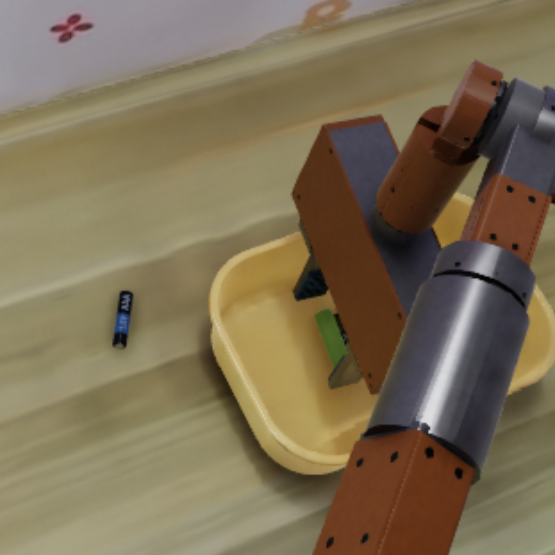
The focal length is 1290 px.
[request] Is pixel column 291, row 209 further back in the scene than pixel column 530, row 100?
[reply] Yes
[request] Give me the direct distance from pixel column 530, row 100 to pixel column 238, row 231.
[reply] 37.3 centimetres
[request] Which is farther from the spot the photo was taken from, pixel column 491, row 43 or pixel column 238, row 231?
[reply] Pixel column 491, row 43
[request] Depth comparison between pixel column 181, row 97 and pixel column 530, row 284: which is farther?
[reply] Pixel column 181, row 97
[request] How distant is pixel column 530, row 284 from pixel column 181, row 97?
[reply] 48.9 centimetres
